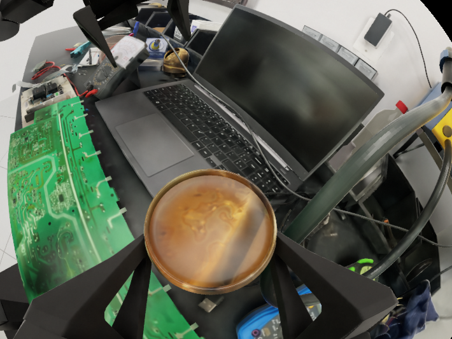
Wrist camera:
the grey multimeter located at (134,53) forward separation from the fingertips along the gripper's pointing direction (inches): 12
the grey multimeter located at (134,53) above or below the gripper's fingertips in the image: above
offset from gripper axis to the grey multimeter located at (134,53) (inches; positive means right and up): [-5, 7]
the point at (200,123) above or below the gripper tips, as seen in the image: above
